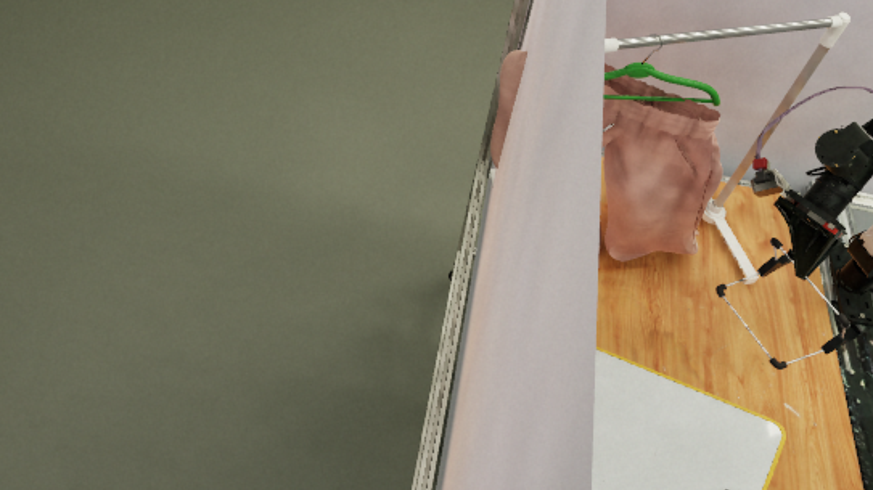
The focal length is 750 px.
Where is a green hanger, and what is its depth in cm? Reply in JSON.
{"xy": [631, 71], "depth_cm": 122.1}
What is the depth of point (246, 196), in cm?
250.3
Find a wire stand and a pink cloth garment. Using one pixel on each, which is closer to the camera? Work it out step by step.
Wire stand: at (836, 343), depth ≈ 120.9 cm
Pink cloth garment: at (653, 175), depth ≈ 135.8 cm
Compare the depths: 120.9 < 135.8
Closer: wire stand
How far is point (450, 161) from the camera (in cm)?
272.3
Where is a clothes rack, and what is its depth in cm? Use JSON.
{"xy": [841, 20], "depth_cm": 126.8}
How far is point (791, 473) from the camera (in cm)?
133.4
